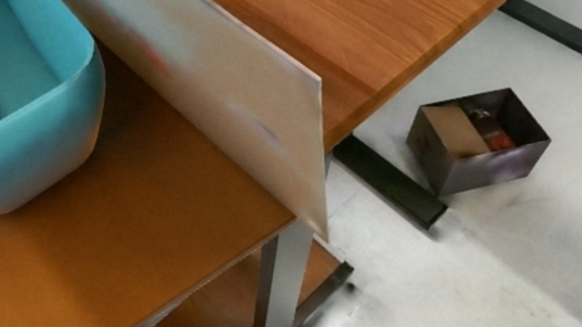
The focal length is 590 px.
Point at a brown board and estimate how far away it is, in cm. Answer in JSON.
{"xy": [234, 105], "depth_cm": 50.8}
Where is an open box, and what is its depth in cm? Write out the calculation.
Pixel: (451, 144)
Edges: (467, 95), (488, 185)
Size in pixels = sqrt((488 - 467)^2 + (185 - 95)^2) = 92 px
Real size: about 20.7 cm
Distance = focal length * real size / size in pixels = 590 * 20.7 / 92 = 132.8 cm
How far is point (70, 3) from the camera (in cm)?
77.7
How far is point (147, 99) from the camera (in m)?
0.735
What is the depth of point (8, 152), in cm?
50.4
